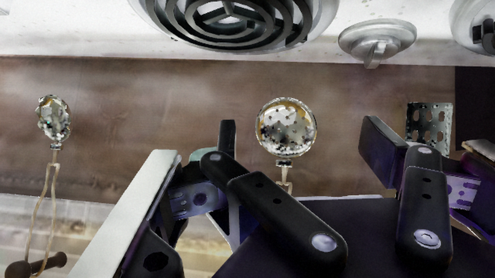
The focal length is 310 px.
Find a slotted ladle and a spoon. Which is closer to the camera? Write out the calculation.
Slotted ladle: pixel (271, 142), depth: about 23.2 cm
Spoon: pixel (52, 117), depth: about 26.6 cm
Compare the depths: 23.2 < 26.6
Answer: slotted ladle
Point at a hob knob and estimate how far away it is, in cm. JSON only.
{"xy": [371, 55], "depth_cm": 22.6}
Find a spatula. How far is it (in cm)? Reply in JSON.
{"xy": [418, 106], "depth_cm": 20.9}
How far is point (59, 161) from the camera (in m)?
0.31
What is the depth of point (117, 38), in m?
0.28
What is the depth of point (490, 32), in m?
0.18
